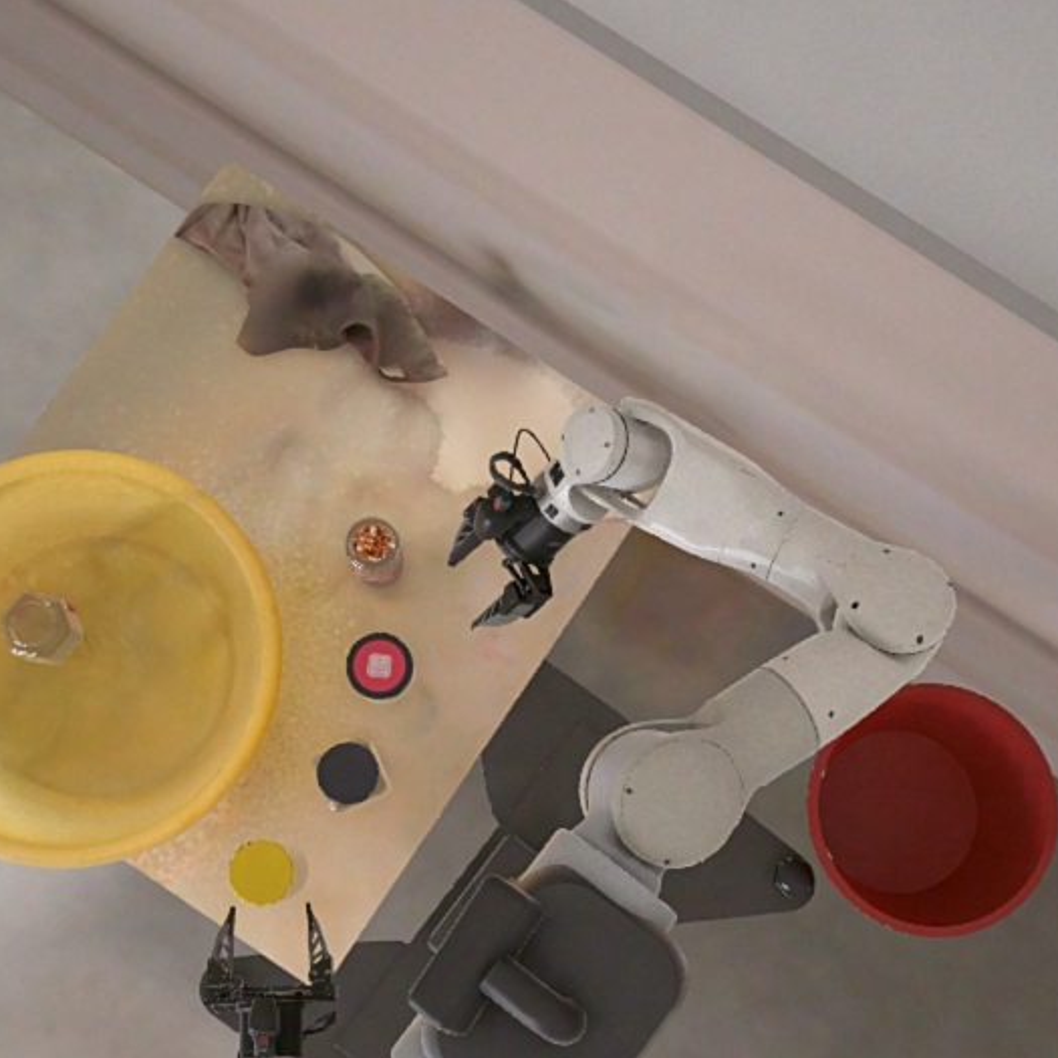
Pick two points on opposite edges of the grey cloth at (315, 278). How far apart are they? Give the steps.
True span ≈ 15.6 cm
Edge pixels: (302, 348), (325, 227)
Span in the image = √((325 − 302)² + (348 − 227)²) = 123 px
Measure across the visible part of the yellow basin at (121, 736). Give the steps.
True span ≈ 48.0 cm
Edge pixels: (72, 449), (72, 868)
Span in the image = 868 − 449 = 419 px
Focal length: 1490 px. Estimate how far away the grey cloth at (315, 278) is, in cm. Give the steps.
Distance = focal length × true span / span in the image = 1490 × 15.6 / 123 = 189.0 cm
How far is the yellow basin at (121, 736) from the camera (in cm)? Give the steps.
Distance = focal length × true span / span in the image = 1490 × 48.0 / 419 = 170.7 cm
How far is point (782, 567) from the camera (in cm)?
141.4
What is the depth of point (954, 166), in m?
1.204
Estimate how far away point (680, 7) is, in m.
1.233
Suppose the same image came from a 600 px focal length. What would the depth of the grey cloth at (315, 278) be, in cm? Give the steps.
Distance = focal length × true span / span in the image = 600 × 15.6 / 123 = 76.1 cm
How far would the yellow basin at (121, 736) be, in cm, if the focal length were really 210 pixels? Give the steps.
Distance = focal length × true span / span in the image = 210 × 48.0 / 419 = 24.1 cm
